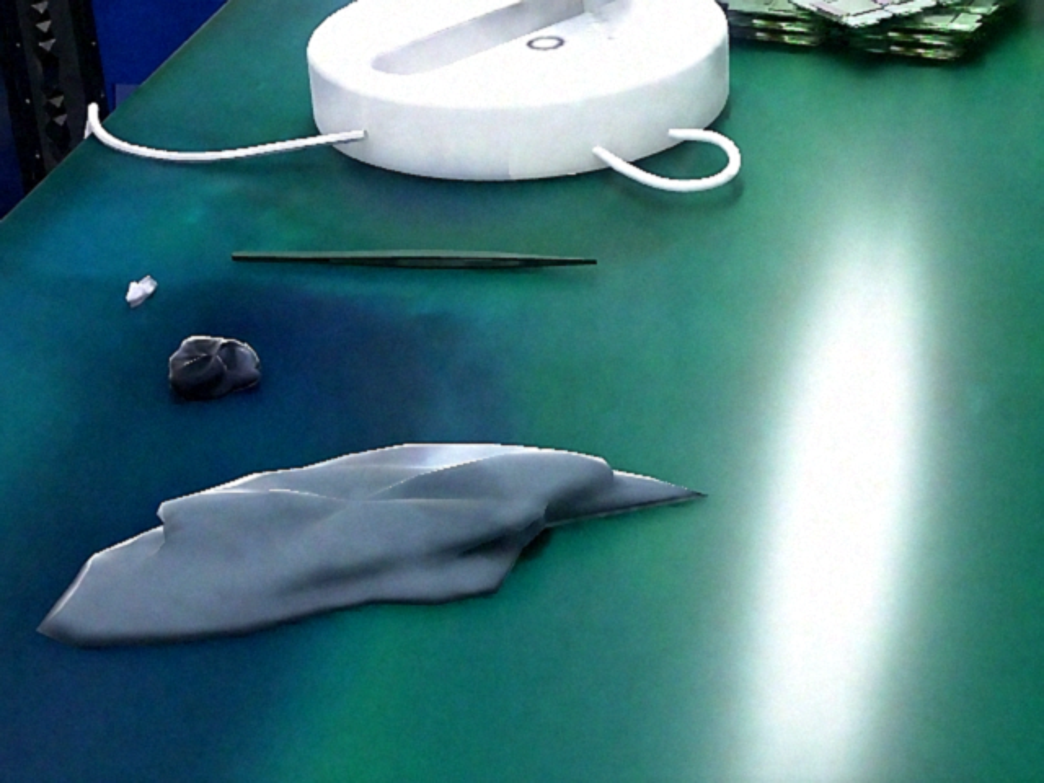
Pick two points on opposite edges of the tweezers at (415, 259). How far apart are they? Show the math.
Physical span ≈ 11.5 cm
Endpoints: (231, 259), (582, 259)
Span in the image = 582 − 231 = 351 px
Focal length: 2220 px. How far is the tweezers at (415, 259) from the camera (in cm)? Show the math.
Depth = focal length × physical span / span in the image = 2220 × 11.5 / 351 = 72.7 cm
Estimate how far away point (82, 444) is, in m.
0.61
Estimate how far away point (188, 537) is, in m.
0.54
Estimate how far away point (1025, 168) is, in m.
0.75
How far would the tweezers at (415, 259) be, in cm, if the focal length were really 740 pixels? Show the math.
Depth = focal length × physical span / span in the image = 740 × 11.5 / 351 = 24.2 cm
